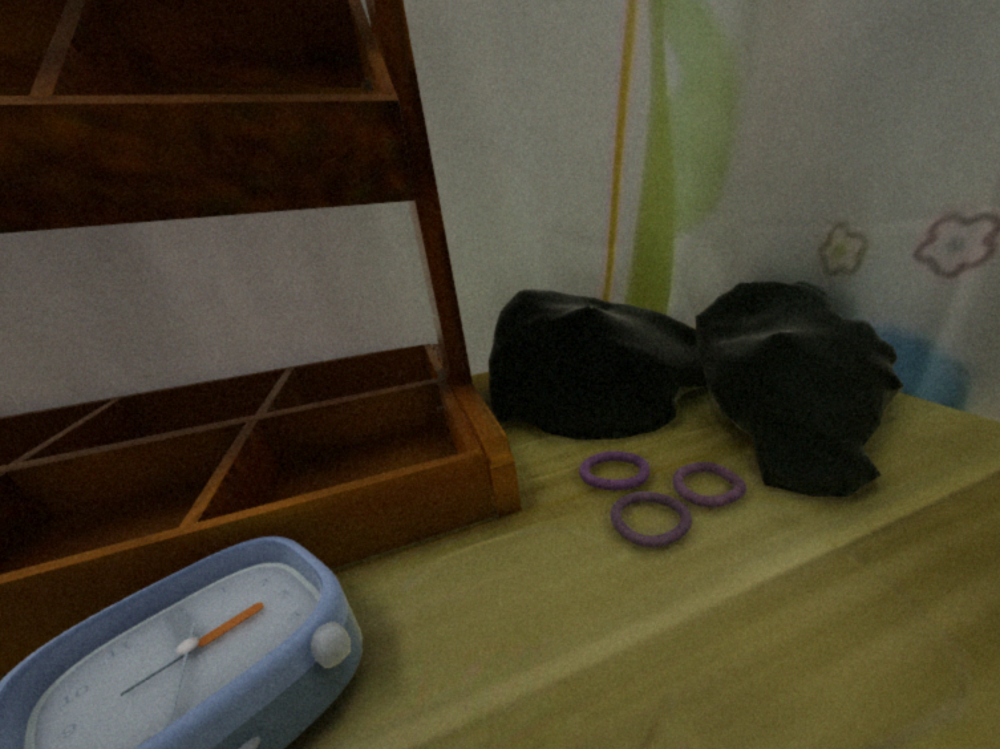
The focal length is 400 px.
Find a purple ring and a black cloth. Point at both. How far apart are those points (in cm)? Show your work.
Purple ring: at (685, 519), depth ≈ 20.9 cm
Black cloth: at (651, 357), depth ≈ 32.2 cm
Gap in the image plane ≈ 10.3 cm
Depth gap = 32.2 − 20.9 = 11.3 cm
Distance = √(gap in the image plane² + depth gap²) = √(10.3² + 11.3²) = 15.3 cm
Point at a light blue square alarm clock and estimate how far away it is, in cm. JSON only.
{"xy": [97, 699], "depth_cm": 12.0}
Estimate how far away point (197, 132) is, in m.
0.175
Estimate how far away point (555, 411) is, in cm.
30.8
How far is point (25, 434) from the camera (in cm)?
33.4
